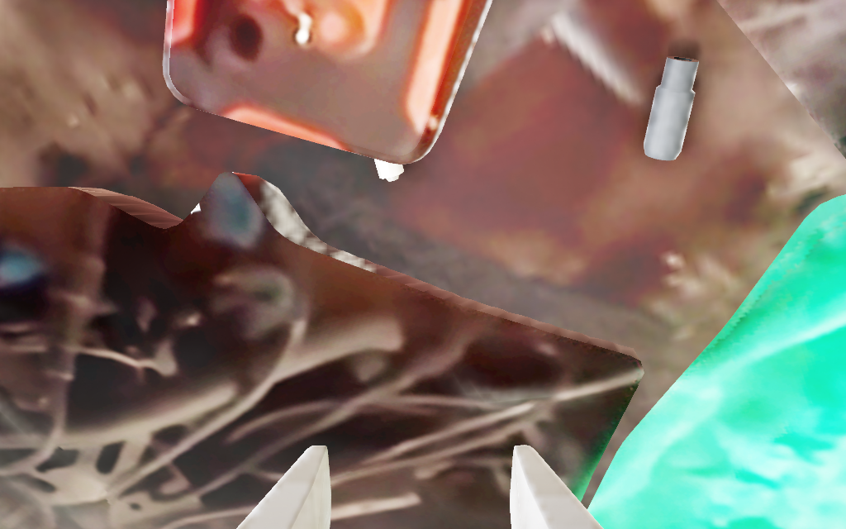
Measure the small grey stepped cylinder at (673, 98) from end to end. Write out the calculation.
Actual size ≈ 3.3 cm
Edge pixels: (660, 159), (683, 57)
Size in the image = √((683 - 660)² + (159 - 57)²) = 105 px
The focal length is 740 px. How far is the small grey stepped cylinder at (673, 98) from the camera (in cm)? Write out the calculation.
Distance = focal length · actual size / size in the image = 740 · 3.3 / 105 = 23.3 cm
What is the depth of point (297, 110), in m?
0.22
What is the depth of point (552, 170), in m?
0.26
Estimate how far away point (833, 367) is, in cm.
19.8
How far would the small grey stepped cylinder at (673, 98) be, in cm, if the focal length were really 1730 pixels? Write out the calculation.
Distance = focal length · actual size / size in the image = 1730 · 3.3 / 105 = 54.4 cm
